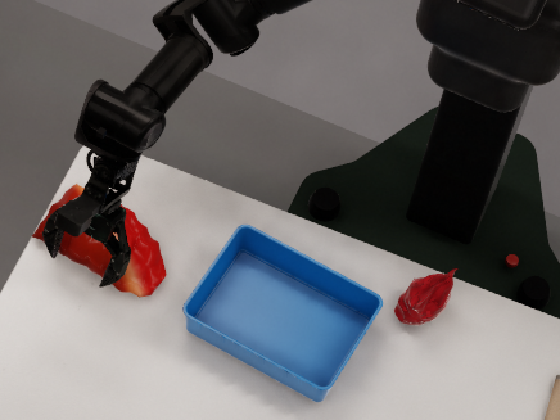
<question>I want to know how far the blue bin is from the camera.</question>
<answer>3.44 meters</answer>
<question>Set the gripper width for the blue bin: how wide is it?</question>
<answer>0.29 meters</answer>
